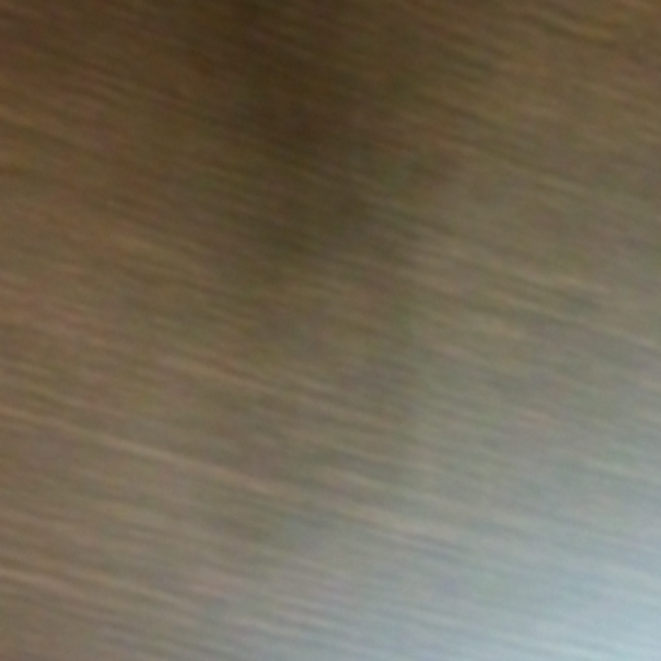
**Question:** Measure the straight-line distance from point (208,70) to point (637,6). [millimeters] Number only.
**Answer:** 46

**Question:** Tell me the distance between the camera and point (601,514). [millimeters] Number only.
**Answer:** 139

**Question:** Under 60 mm from the camera, point (637,6)?
**Answer:** nope

**Question:** Distance of point (54,88) relative to point (539,291)? [millimeters] Number only.
**Answer:** 57

**Question:** Distance of point (539,291) from the lens? [millimeters] Number only.
**Answer:** 131

**Question:** What's the z-distance of point (469,351) from the camera? [millimeters] Number only.
**Answer:** 134

**Question:** What depth would a depth sensor at the camera report for point (208,70)? [millimeters] Number only.
**Answer:** 127

**Question:** So how far away from us is point (54,88) in this picture? [millimeters] Number only.
**Answer:** 129

